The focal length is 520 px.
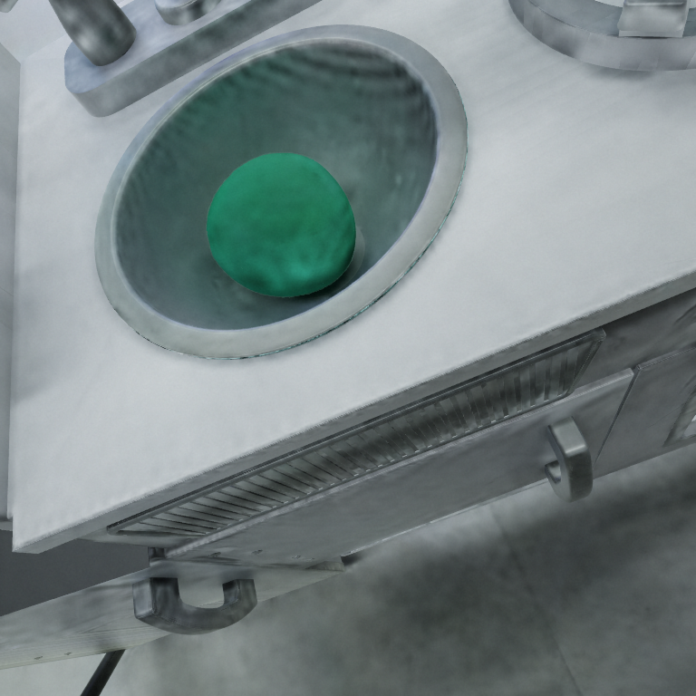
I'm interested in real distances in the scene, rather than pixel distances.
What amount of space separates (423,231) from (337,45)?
0.115 m

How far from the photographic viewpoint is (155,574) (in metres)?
0.290

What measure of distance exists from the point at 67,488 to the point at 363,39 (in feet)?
0.707

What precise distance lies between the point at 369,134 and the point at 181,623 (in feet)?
0.947

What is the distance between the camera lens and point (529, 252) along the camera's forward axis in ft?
0.544

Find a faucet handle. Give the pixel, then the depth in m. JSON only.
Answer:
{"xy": [96, 24], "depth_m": 0.248}

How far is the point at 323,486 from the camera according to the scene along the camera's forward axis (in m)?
0.226

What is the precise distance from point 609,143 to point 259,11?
17.6cm

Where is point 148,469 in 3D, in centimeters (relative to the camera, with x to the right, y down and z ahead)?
(-6.8, 4.2, 17.9)

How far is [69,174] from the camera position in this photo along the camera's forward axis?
0.262 m

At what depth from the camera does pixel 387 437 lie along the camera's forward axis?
19.7 cm

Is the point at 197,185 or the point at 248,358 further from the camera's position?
the point at 197,185

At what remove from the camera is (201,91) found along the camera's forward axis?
25.1 cm

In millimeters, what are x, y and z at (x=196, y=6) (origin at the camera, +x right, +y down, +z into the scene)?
(-72, -162, 249)

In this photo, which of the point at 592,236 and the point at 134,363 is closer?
the point at 592,236

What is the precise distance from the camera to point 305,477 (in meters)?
0.208

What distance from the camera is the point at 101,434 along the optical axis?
19.1 cm

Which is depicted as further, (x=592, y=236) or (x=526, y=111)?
(x=526, y=111)
